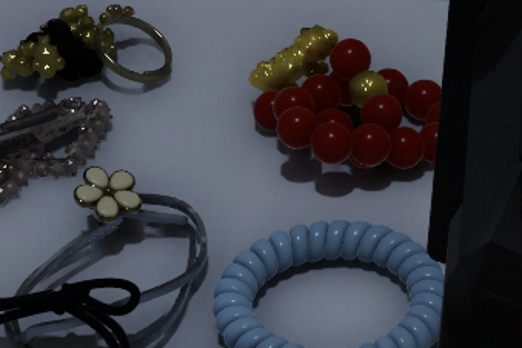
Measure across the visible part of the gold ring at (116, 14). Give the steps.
Physical span ≈ 2.3 cm
Opposite edges: (100, 16), (163, 80)
Apparent span = √((163 - 100)² + (80 - 16)²) = 90 px
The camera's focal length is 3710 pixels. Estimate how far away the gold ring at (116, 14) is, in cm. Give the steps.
Distance from the camera = focal length · physical span / apparent span = 3710 · 2.3 / 90 = 94.8 cm
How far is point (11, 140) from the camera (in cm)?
93.2
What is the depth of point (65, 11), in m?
0.96
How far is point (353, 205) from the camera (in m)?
0.91
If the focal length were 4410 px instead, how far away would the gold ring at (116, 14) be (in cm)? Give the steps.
Distance from the camera = focal length · physical span / apparent span = 4410 · 2.3 / 90 = 112.7 cm
